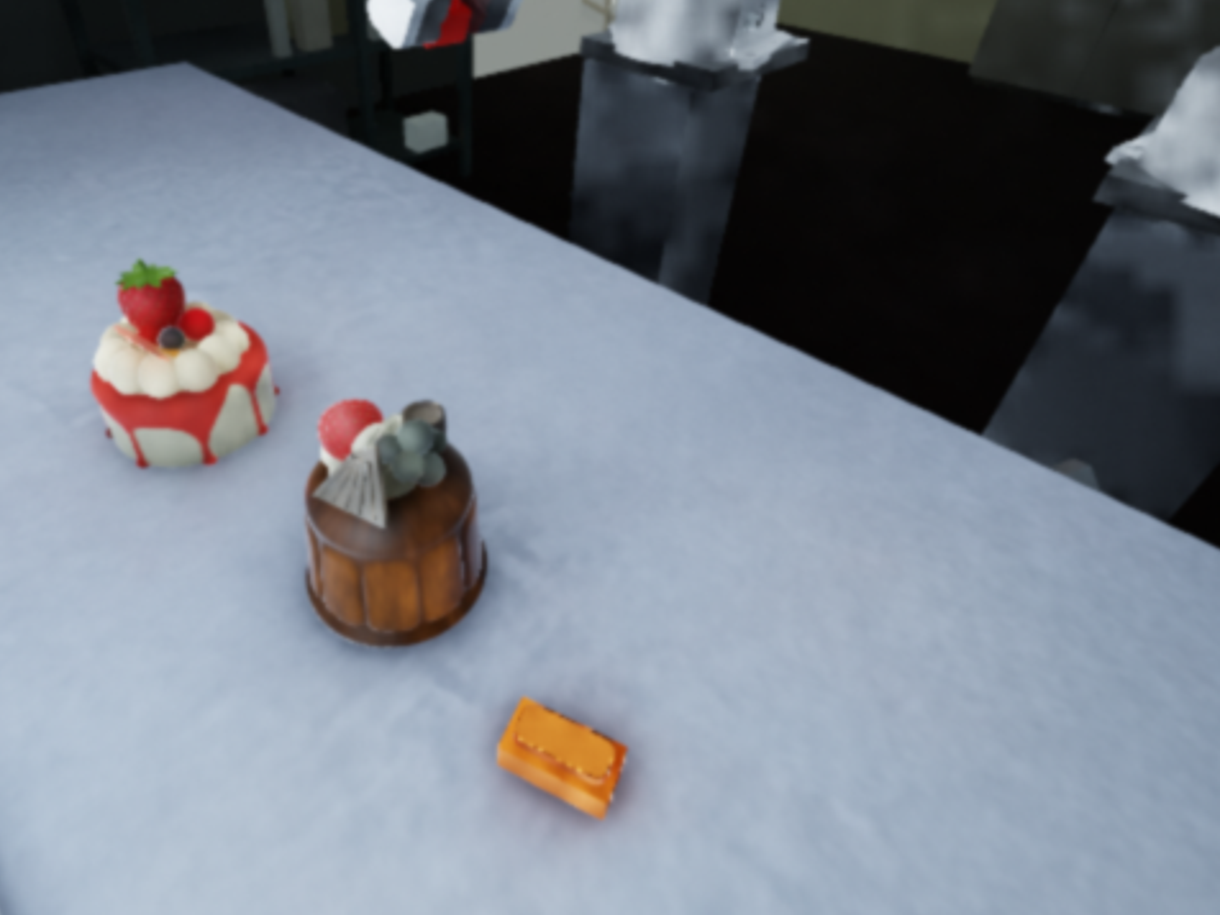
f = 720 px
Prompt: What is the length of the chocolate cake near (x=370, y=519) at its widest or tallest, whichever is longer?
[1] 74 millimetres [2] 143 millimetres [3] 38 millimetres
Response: 1

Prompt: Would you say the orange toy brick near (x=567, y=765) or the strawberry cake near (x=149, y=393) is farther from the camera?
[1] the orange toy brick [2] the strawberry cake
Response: 2

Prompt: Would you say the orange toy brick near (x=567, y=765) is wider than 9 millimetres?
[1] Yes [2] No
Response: 1

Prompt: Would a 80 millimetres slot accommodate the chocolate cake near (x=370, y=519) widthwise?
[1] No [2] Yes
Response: 2

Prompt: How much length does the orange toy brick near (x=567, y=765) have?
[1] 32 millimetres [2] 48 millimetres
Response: 1

